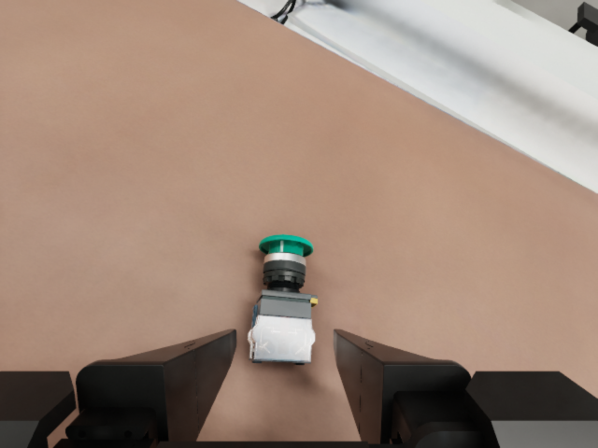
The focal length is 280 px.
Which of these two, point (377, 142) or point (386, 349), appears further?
point (377, 142)

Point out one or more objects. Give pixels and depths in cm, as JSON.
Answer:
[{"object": "green button", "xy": [287, 319], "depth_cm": 16.6}]

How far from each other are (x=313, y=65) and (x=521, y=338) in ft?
1.195

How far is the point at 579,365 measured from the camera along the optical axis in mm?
240

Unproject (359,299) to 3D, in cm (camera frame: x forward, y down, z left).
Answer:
(21.7, 5.8, -4.7)

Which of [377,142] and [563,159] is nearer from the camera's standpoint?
[377,142]

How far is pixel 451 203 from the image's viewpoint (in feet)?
0.977

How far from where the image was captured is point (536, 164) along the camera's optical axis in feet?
1.240

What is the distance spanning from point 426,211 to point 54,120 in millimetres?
337

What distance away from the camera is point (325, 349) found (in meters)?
0.193

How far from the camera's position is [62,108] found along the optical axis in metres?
0.232

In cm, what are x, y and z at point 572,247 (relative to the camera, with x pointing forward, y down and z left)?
(31.3, 2.7, -30.6)

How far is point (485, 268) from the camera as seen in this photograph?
0.266 metres

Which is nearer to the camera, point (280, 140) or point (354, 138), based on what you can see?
point (280, 140)

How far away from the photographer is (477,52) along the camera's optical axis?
0.522 metres

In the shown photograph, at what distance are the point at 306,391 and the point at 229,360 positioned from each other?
6.3 centimetres

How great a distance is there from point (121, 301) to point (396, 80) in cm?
42.7

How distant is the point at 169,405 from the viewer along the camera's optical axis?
94mm
